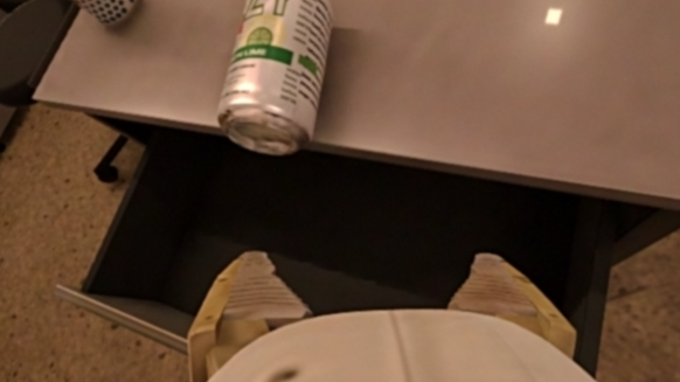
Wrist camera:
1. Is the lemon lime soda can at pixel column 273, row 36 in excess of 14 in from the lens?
no
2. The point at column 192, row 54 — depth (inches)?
14.5 in
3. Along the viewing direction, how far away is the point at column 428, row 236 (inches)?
19.0 in
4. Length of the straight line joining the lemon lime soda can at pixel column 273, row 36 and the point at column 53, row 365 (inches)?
61.5 in
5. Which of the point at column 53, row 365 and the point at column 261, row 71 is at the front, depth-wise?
the point at column 261, row 71
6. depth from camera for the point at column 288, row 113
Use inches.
9.7 in
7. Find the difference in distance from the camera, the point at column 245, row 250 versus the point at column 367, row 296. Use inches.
3.1 in
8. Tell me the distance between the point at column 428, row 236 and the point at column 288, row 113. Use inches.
11.6 in
